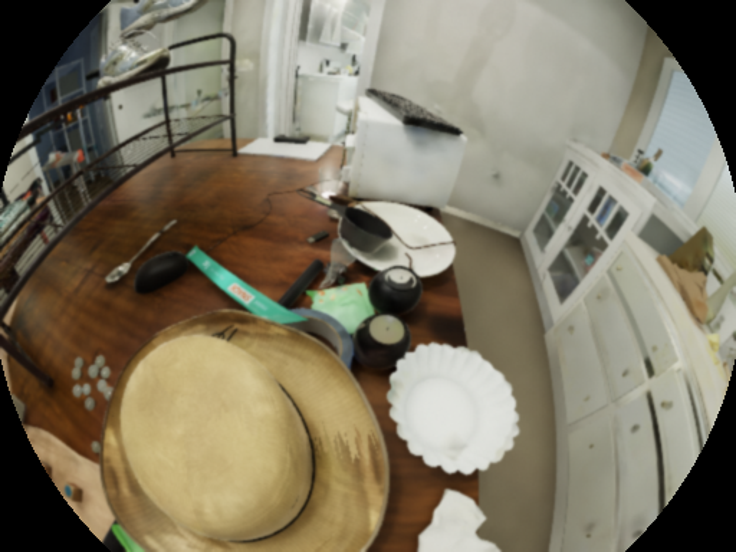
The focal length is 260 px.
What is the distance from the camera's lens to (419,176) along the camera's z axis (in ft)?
1.68

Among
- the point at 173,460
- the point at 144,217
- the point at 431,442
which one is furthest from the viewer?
the point at 144,217

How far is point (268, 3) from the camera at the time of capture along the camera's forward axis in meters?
1.16

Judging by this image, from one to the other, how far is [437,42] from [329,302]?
2.02 metres

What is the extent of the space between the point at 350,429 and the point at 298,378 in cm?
6.9

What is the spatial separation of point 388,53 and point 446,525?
227.5 centimetres

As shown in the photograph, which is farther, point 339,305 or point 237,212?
point 237,212

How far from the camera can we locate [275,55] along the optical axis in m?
1.60

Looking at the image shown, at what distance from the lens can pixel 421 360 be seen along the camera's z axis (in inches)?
11.65

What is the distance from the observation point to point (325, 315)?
310 mm

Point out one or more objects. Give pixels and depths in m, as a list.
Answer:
- wire shoe rack (232, 58): 0.472 m
- white rectangular slab (270, 145): 0.780 m
- tan straw hat (227, 416): 0.128 m
- white fluted bowl (434, 393): 0.291 m
- white toaster oven (380, 143): 0.459 m

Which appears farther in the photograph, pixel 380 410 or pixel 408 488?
pixel 380 410

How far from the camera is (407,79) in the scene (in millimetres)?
1542

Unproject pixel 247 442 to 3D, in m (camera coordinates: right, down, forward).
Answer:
(-0.072, 0.100, 0.123)

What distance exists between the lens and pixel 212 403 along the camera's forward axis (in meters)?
0.13

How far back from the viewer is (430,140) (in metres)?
0.46

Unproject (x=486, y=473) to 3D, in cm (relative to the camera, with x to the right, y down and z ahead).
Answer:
(51.0, 85.0, 80.6)

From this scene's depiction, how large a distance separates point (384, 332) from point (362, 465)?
0.470 ft
